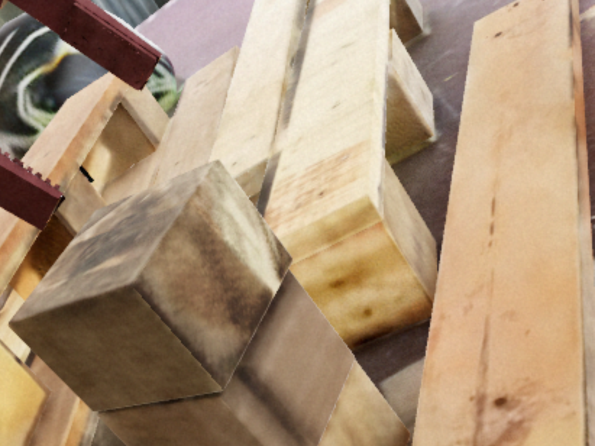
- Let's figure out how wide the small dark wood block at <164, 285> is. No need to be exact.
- around 0.12 m
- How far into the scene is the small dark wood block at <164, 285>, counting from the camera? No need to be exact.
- around 0.34 m
